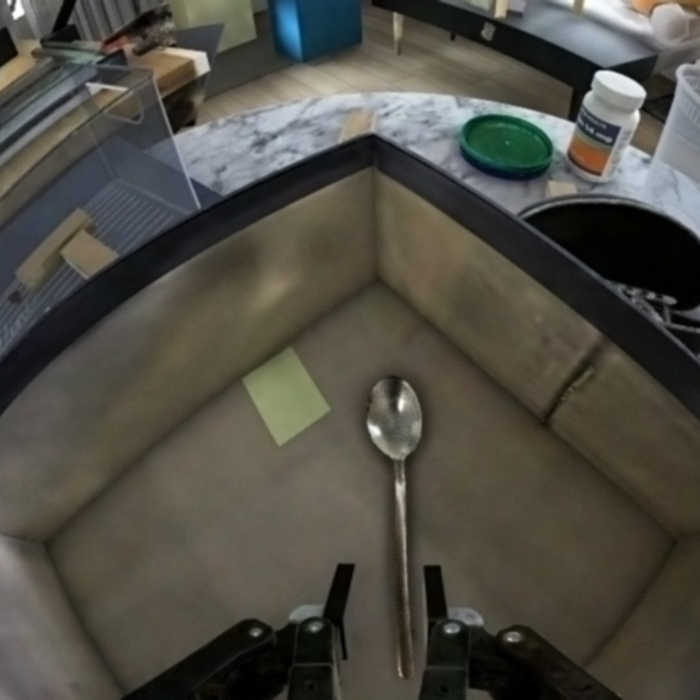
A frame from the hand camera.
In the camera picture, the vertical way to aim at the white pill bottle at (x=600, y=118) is up.
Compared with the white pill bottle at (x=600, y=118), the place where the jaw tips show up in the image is lower.
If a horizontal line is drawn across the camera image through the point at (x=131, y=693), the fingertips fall above it.
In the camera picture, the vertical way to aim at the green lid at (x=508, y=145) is up.
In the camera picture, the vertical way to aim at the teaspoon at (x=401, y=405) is up.
